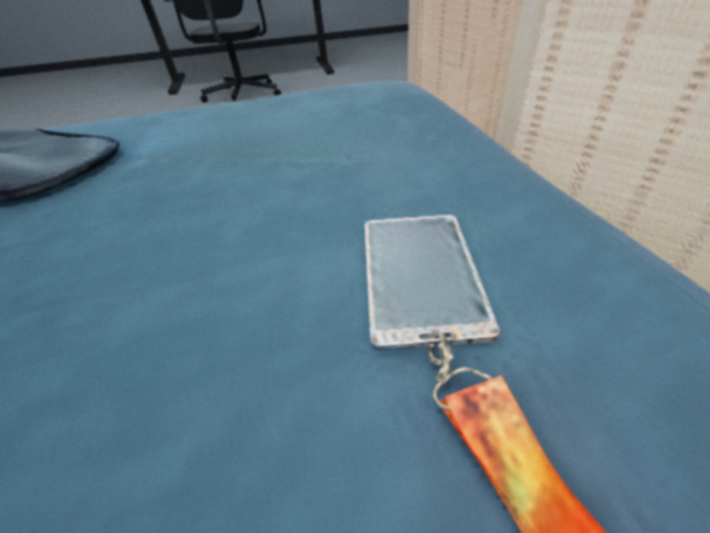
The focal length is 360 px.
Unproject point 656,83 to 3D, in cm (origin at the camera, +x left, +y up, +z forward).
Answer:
(-28.4, 17.1, 32.2)

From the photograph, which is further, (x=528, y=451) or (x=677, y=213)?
(x=677, y=213)

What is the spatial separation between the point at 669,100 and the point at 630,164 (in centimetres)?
6.6

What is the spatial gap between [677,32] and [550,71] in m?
0.107

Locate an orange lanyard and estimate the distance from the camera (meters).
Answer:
[490, 429], 0.117 meters

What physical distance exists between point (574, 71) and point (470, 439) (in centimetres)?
40.6

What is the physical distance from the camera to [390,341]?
0.152m

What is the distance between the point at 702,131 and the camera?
0.315 meters

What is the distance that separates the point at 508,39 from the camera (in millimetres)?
638

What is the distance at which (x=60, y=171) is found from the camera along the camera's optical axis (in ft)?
0.996

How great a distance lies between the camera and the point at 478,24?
2.222 feet

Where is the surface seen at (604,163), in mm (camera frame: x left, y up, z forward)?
(-278, 114, 384)

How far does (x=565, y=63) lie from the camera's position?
0.366m

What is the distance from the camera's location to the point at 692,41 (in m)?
0.293

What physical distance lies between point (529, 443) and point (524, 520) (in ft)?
0.068

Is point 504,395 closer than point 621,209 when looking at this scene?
Yes

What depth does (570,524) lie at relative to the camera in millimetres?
94

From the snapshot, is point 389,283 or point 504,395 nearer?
point 504,395

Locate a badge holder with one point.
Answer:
(426,275)
